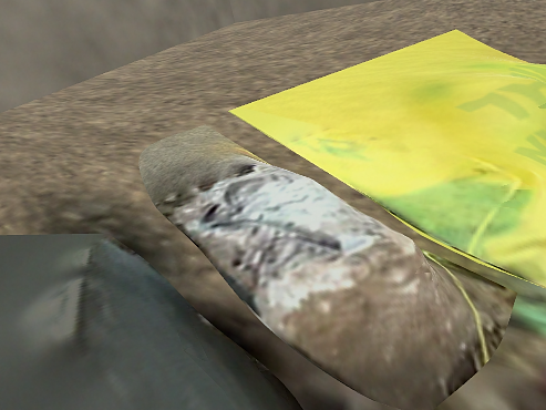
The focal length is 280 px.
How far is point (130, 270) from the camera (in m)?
0.421
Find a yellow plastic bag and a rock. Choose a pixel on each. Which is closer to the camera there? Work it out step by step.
Yellow plastic bag: pixel (410, 146), depth ≈ 41.7 cm
Rock: pixel (416, 358), depth ≈ 25.7 cm
Compare the depths: 25.7 < 41.7
Closer to the camera: rock
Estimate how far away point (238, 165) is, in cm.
46.5
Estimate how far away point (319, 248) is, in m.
0.309
